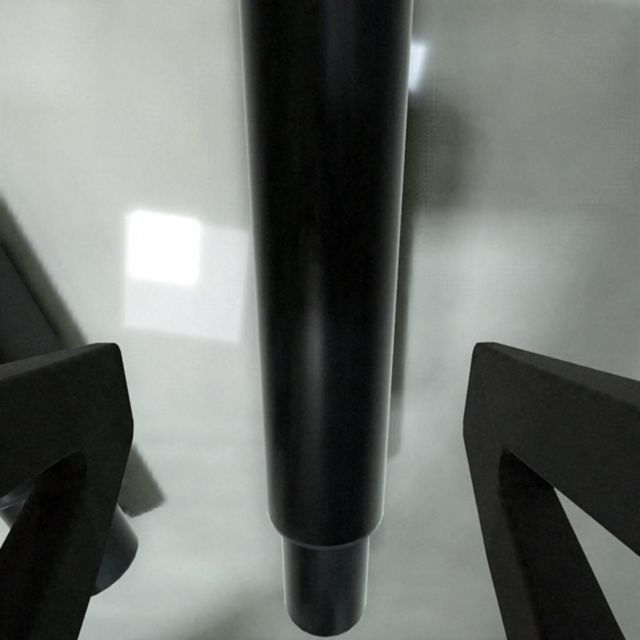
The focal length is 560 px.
[request] Where along the depth axis is the black support pole at [335, 344], counting from the camera? (Unit: cm) Tell me briefly.
[reply] About 10 cm.
[request] Please tell me the depth of the point at [292, 453] as seen from the camera. (Unit: cm) Answer in a sentence.
[reply] The point at [292, 453] sits about 11 cm away.
[request] What's the range from the camera to the point at [449, 84]? (Unit: cm) Tell me briefly.
[reply] 11 cm.
[request] What is the depth value of the point at [529, 325]? (Unit: cm) Tell me briefly.
[reply] Maybe 13 cm.
